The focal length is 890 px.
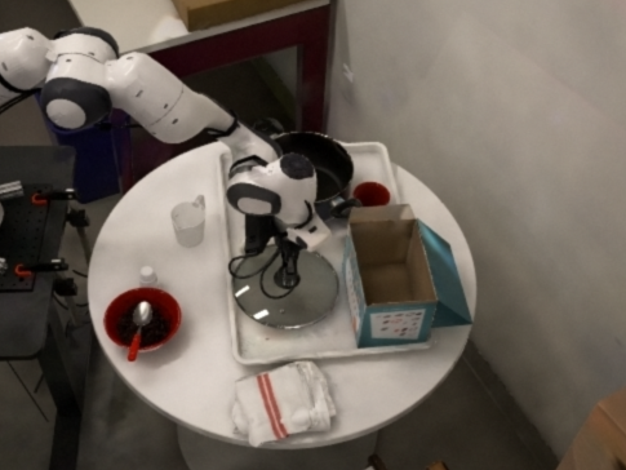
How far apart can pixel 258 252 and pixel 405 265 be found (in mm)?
441

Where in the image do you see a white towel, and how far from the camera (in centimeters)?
(261, 395), 184.9 centimeters

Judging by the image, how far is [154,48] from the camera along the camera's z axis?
2645 mm

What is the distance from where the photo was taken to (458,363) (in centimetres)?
285.8

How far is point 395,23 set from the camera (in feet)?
8.436

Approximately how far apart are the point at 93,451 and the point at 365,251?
3.578 feet

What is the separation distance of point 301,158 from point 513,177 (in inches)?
29.04

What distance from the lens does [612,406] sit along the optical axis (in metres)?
1.277

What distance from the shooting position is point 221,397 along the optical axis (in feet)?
6.212

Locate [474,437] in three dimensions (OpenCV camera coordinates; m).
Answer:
(0.489, 0.612, 2.693)

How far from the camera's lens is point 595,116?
191.3cm

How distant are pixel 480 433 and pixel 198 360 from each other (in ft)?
3.675

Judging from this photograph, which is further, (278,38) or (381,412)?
(278,38)

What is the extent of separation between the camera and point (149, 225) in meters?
2.184

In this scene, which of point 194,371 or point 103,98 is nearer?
point 103,98

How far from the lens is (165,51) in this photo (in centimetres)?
267.4

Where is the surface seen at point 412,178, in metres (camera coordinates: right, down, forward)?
(0.261, -0.147, 2.332)

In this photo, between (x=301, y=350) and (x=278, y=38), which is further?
(x=278, y=38)
